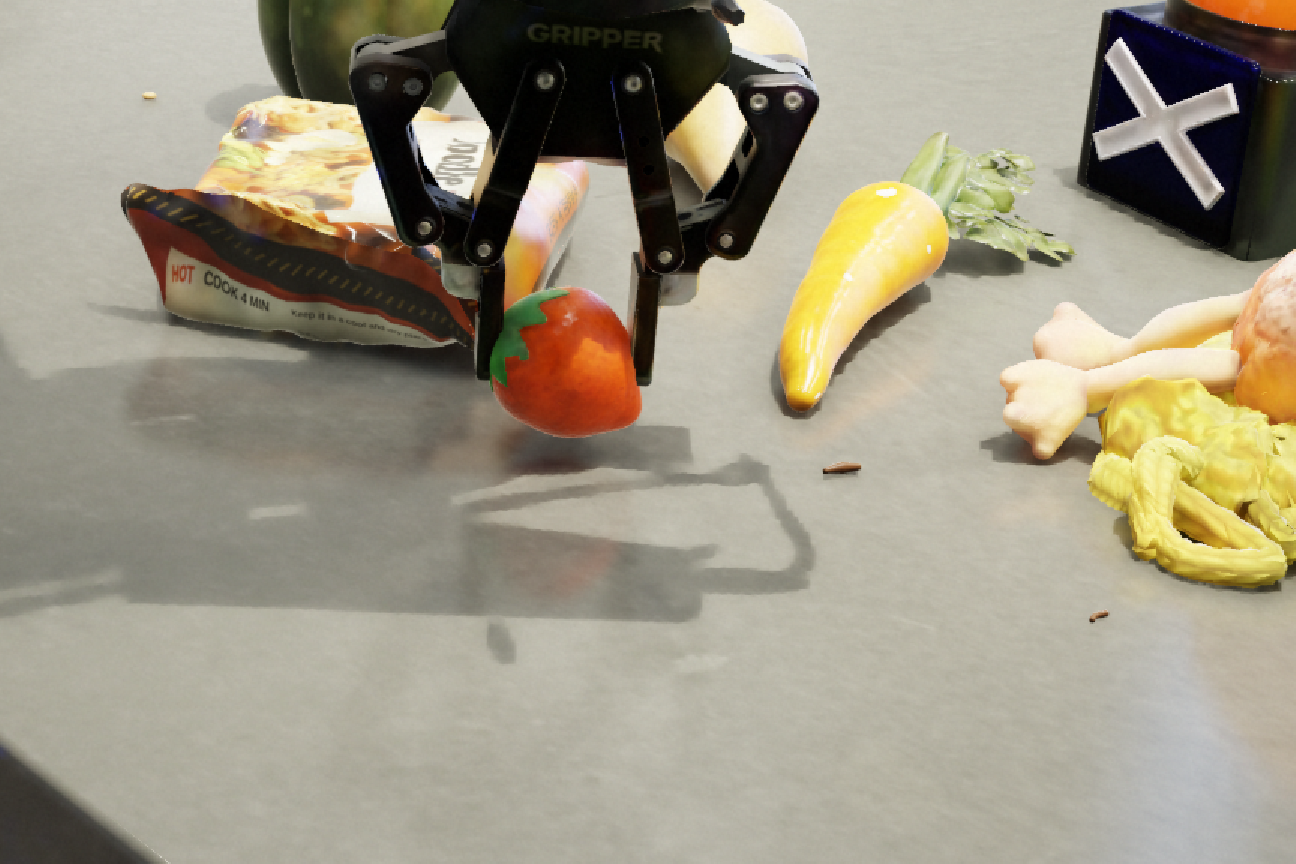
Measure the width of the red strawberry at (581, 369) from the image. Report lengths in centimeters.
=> 4.3 cm
